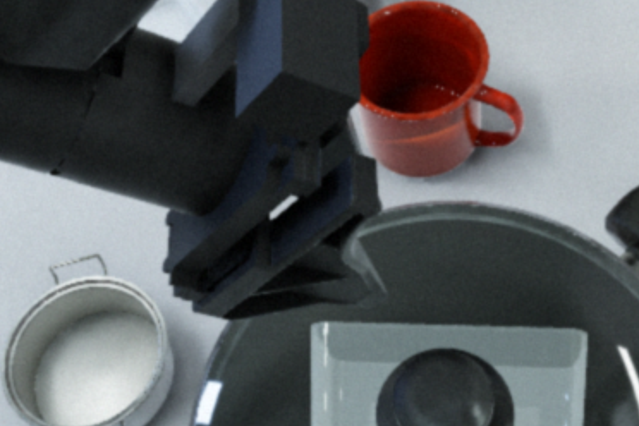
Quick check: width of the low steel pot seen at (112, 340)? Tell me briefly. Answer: The low steel pot seen at (112, 340): about 0.101 meters.
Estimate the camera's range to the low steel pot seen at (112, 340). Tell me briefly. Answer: Estimated at 0.668 meters.
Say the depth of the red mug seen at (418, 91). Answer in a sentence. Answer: I'd estimate 0.741 meters.
